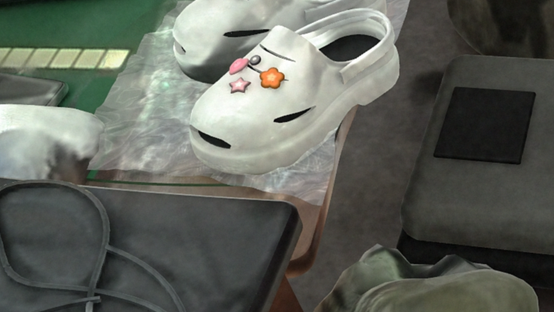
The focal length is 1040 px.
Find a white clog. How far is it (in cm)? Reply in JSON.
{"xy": [277, 110], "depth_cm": 100.9}
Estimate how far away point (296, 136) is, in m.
1.024
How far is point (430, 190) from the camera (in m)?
1.730
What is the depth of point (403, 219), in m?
1.734
